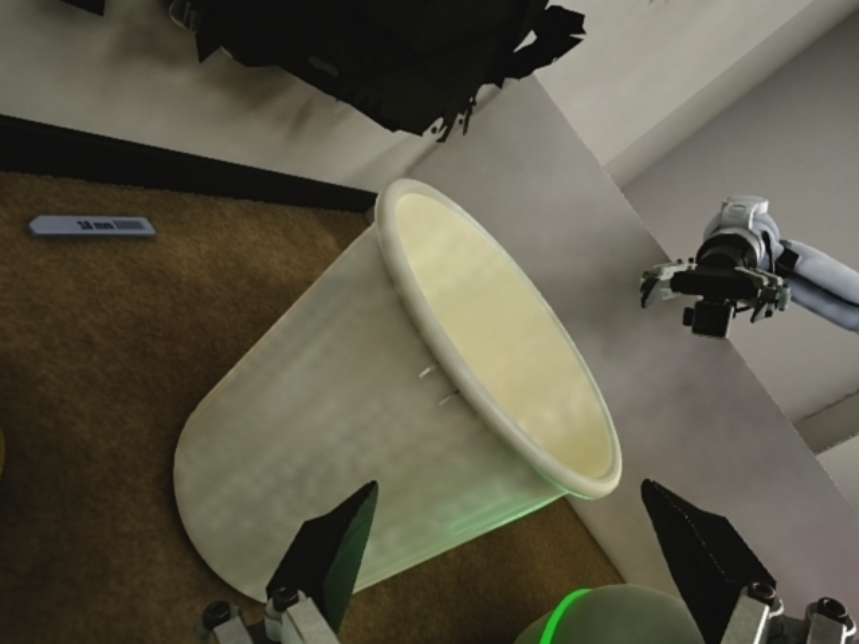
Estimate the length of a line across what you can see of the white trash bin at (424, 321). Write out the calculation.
True size ~ 33.5 cm
Edges: (174, 463), (555, 316)
Size in the image = sqrt((555 - 174)**2 + (463 - 316)**2) = 408 px
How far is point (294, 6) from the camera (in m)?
0.35
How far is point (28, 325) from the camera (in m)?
0.34
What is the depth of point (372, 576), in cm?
34.7
